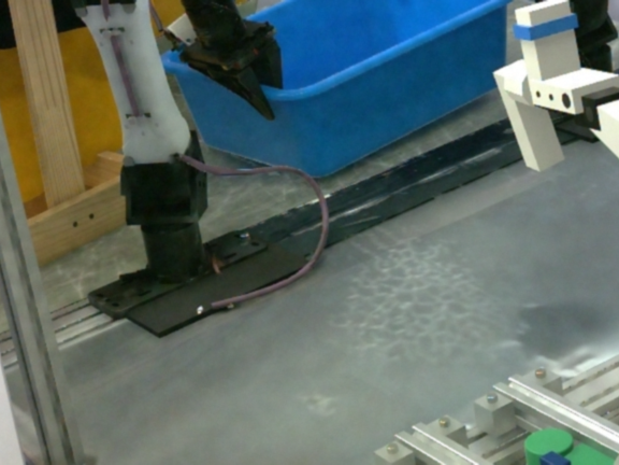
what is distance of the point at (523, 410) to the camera 1.58 m
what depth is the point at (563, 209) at 1.98 m
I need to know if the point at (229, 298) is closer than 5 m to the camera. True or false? True
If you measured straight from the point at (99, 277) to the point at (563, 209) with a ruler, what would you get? 0.52 m
